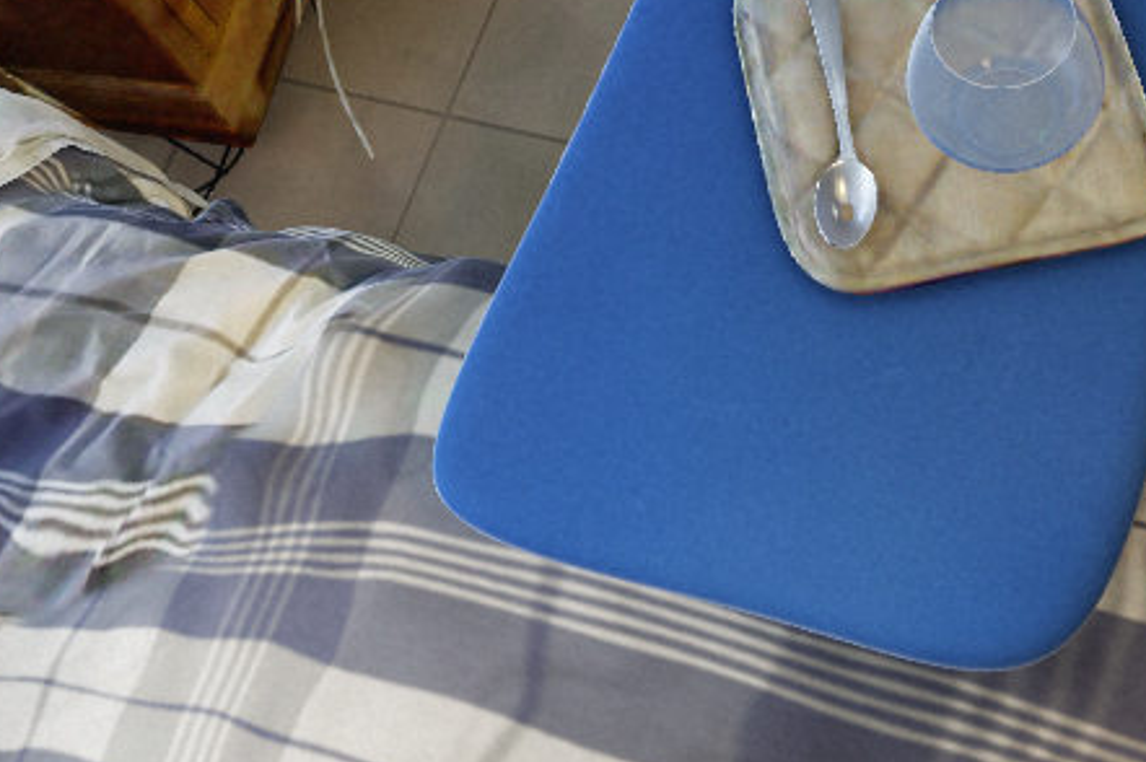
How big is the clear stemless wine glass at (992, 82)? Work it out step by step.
Physical size ≈ 10.2 cm
Opposite edges: (933, 142), (1075, 0)
Size in the image = √((1075 - 933)² + (142 - 0)²) = 201 px
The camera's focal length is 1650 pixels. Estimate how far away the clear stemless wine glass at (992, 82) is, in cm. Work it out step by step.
Distance = focal length × physical size / size in the image = 1650 × 10.2 / 201 = 83.7 cm
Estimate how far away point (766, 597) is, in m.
0.82
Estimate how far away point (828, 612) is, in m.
0.81
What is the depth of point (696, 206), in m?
0.92
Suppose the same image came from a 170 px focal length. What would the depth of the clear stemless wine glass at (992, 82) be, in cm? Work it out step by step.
Distance = focal length × physical size / size in the image = 170 × 10.2 / 201 = 8.6 cm
